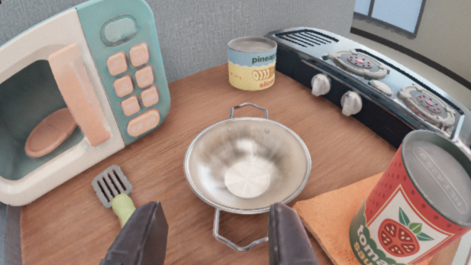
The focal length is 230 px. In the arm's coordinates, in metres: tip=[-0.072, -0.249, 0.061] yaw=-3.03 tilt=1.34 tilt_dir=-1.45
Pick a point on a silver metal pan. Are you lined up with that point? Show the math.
Silver metal pan: at (246, 154)
Going straight down, the gripper lands at: (219, 238)
Error right in the image ≈ 0.015 m
Error up in the image ≈ 0.092 m
Image right, in the arm's axes = (cos(yaw), sin(yaw)) = (cos(-3.03), sin(-3.03)) = (-0.994, -0.111)
Image up, in the arm's axes = (-sin(yaw), cos(yaw)) = (0.111, -0.994)
Move = error right × image right + error up × image up = 0.015 × (-0.994, -0.111) + 0.092 × (0.111, -0.994) = (-0.005, -0.093) m
Goal = tip + move = (-0.072, -0.249) + (-0.005, -0.093) = (-0.077, -0.342) m
Distance to move = √((-0.005)² + (-0.093)²) = 0.093 m
Lined up (within 0.02 m)? 0.093 ≥ 0.02, so no
